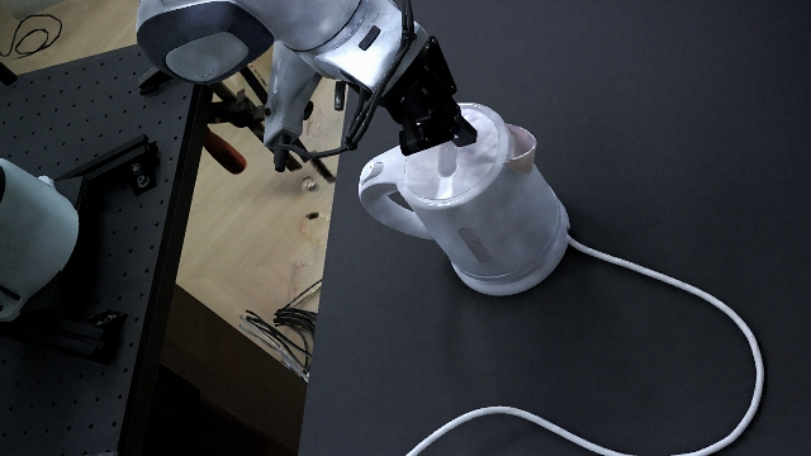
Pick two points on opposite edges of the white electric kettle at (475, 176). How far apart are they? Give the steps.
True size ≈ 14.3 cm
Edge pixels: (436, 241), (509, 124)
Size in pixels = sqrt((509 - 436)^2 + (241 - 124)^2) = 138 px
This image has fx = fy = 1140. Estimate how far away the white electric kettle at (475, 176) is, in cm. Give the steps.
Depth = focal length * true size / size in pixels = 1140 * 14.3 / 138 = 118.1 cm
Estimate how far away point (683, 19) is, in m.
1.30
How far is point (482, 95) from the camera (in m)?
1.37
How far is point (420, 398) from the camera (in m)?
1.20
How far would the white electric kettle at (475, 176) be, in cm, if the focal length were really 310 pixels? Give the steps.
Depth = focal length * true size / size in pixels = 310 * 14.3 / 138 = 32.1 cm
